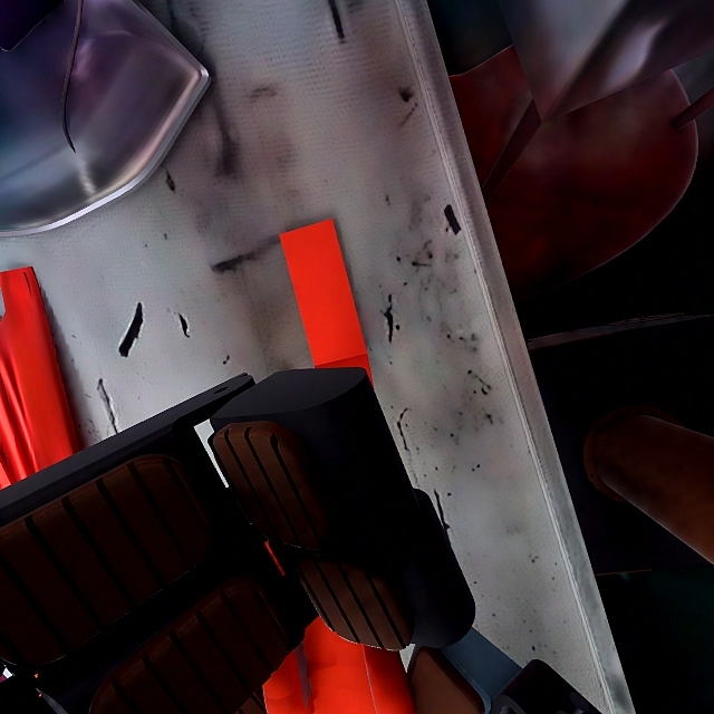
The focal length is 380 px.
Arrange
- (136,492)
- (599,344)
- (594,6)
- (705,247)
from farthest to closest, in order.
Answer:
(705,247) > (599,344) > (594,6) > (136,492)

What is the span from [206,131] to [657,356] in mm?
825

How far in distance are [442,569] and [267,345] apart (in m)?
0.215

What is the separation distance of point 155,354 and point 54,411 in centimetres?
7.4

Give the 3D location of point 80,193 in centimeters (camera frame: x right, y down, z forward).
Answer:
(-17.4, -10.3, 24.0)

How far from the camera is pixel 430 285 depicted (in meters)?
0.239

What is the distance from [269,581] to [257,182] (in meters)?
0.242

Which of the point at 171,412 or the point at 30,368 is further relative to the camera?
the point at 30,368

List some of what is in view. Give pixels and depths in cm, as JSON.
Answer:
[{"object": "orange strip", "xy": [30, 338], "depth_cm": 25.5}]

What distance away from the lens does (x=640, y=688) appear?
103.7 centimetres

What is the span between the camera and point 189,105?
240 millimetres

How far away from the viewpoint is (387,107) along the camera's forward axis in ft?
0.771

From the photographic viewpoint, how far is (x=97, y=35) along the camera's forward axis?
20.6cm

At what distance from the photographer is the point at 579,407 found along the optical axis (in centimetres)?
73.8

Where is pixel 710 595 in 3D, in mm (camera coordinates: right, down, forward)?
(927, 625, 1001)

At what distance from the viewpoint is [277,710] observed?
98 mm

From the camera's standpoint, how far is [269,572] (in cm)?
6.5

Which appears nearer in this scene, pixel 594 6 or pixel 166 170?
pixel 166 170
